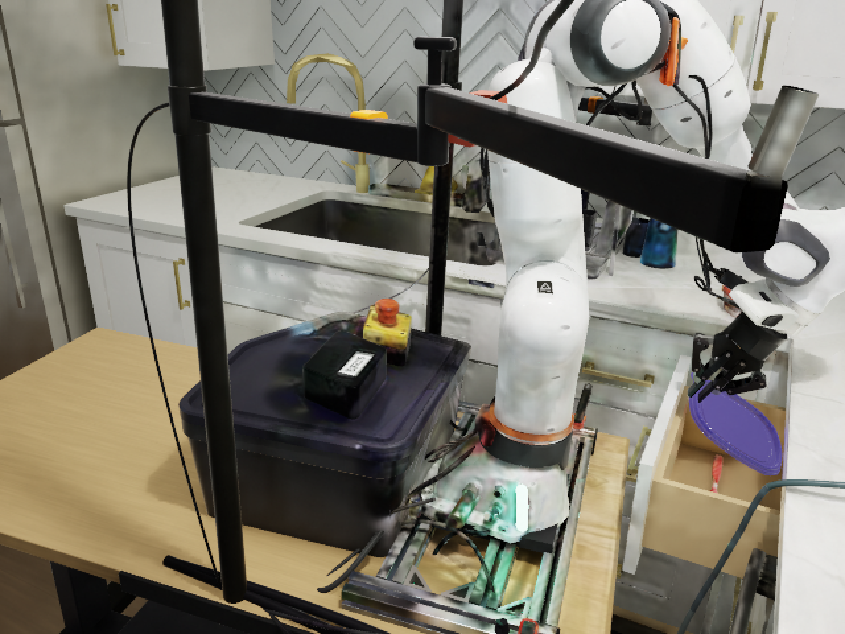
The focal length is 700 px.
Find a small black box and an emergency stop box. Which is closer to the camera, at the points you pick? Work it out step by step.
Small black box: at (339, 371), depth ≈ 98.0 cm
Emergency stop box: at (394, 338), depth ≈ 109.7 cm
Depths: 98.0 < 109.7
Closer: small black box
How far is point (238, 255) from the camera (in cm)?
185.9
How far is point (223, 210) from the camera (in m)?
2.045
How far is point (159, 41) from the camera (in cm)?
211.0
